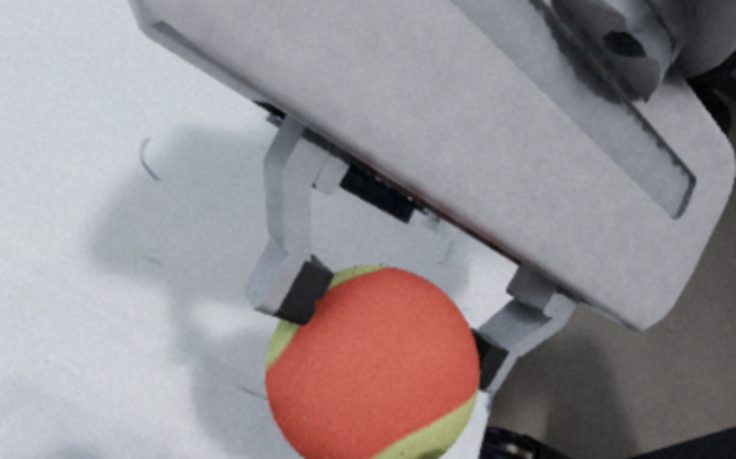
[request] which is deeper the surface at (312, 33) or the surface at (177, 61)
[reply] The surface at (177, 61)
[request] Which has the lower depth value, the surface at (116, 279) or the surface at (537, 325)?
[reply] The surface at (537, 325)
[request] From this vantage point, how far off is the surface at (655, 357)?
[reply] 143.0 cm
